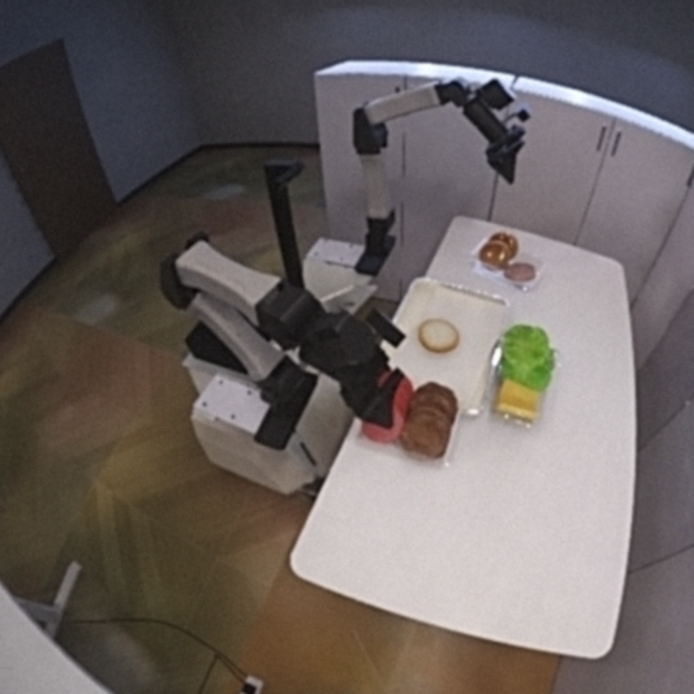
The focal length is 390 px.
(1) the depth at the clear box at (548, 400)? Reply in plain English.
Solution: Around 28.7 inches.
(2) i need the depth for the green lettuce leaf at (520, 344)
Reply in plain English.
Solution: 30.8 inches or so.
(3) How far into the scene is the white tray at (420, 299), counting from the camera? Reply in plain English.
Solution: Somewhere near 39.4 inches.
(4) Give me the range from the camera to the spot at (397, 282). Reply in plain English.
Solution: Roughly 82.3 inches.
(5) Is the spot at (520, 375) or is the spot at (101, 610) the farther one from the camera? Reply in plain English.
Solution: The spot at (101, 610) is the farther one.
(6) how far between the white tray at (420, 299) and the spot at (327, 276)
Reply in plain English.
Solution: Roughly 13.7 inches.
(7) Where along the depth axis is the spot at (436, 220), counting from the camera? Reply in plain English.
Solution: 67.6 inches, roughly.
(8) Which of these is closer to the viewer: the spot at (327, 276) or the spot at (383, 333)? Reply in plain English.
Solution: The spot at (383, 333), by the look of it.
